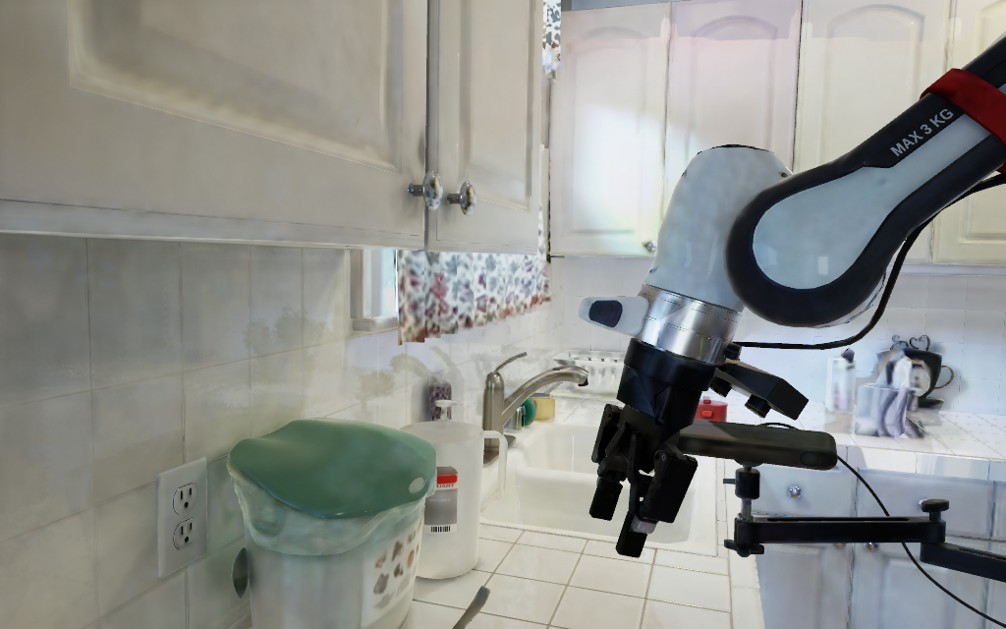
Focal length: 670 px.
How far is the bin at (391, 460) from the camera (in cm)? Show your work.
Physical size ~ 24.7 cm
Edges: (238, 468), (435, 468)
Size in pixels = 435 - 238 = 197 px
Distance = focal length * physical size / size in pixels = 670 * 24.7 / 197 = 84.0 cm
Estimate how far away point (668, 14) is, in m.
2.087
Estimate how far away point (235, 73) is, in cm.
33.9
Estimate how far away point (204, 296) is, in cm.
75.1
